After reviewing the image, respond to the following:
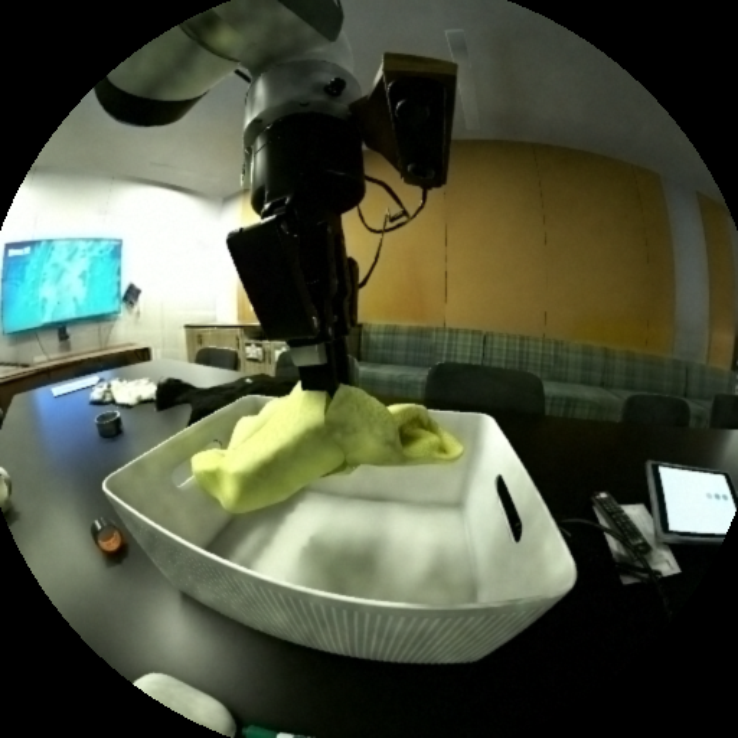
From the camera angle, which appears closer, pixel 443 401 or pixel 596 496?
pixel 596 496

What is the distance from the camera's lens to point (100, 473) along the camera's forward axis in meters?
0.343

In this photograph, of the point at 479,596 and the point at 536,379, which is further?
the point at 536,379

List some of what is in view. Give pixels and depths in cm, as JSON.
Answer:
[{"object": "cloth", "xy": [123, 398], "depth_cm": 68.8}, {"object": "tablet", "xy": [655, 476], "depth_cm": 26.8}, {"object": "yellow towel", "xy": [333, 433], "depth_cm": 13.9}]

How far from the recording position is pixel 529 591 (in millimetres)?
132

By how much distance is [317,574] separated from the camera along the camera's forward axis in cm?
25.9

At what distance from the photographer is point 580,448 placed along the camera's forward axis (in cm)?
53.3

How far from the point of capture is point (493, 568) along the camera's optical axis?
0.685 feet

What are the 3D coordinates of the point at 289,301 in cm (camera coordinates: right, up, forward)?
(-3.5, 2.9, 11.2)

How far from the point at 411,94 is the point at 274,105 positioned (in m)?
0.078

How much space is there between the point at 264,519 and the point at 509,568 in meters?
0.335

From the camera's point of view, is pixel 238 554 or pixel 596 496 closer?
pixel 238 554

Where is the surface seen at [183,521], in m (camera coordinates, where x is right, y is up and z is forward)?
(-0.228, -0.187, 0.242)

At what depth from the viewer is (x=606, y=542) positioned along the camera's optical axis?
0.788 feet

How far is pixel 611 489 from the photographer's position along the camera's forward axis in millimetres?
355

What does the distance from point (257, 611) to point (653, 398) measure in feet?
4.662

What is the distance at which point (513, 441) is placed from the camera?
2.002 ft

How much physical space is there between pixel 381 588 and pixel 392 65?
16.96 inches
